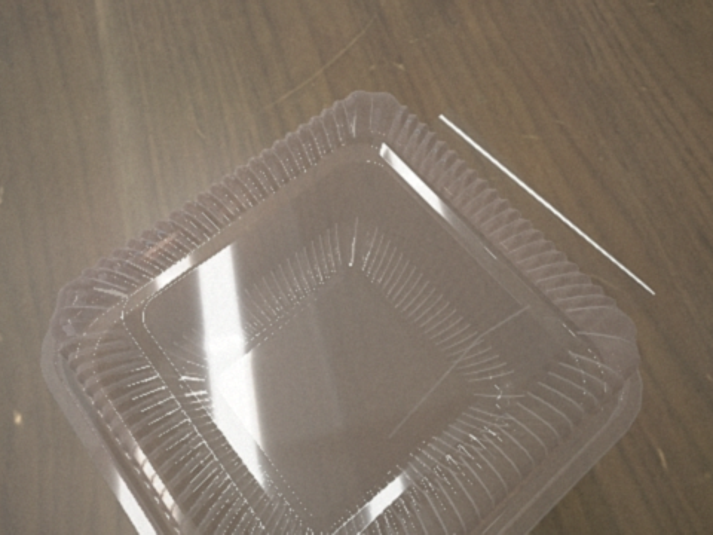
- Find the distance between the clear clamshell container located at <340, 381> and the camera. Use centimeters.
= 10.8
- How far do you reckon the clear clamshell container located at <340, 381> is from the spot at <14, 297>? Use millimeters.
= 155
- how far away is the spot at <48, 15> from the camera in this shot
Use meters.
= 0.248
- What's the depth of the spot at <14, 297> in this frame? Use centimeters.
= 19.7
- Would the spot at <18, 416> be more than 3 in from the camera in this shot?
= yep
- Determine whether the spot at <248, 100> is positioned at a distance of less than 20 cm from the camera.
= nope
